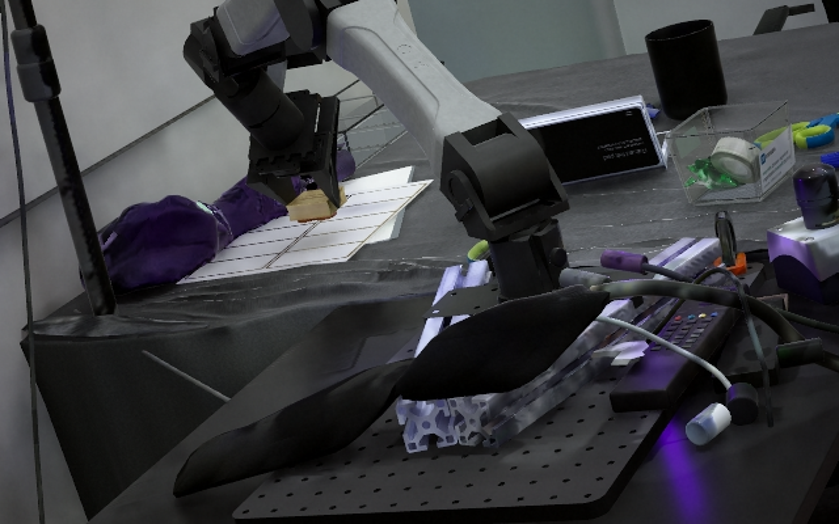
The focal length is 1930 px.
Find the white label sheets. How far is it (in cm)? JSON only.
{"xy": [278, 244], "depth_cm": 221.9}
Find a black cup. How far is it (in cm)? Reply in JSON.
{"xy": [688, 79], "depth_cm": 226.2}
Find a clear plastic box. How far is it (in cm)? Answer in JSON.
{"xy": [712, 164], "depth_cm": 191.8}
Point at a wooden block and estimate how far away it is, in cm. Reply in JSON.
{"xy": [303, 212], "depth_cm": 216.2}
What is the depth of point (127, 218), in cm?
216.8
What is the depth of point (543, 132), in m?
2.067
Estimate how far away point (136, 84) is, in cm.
239.2
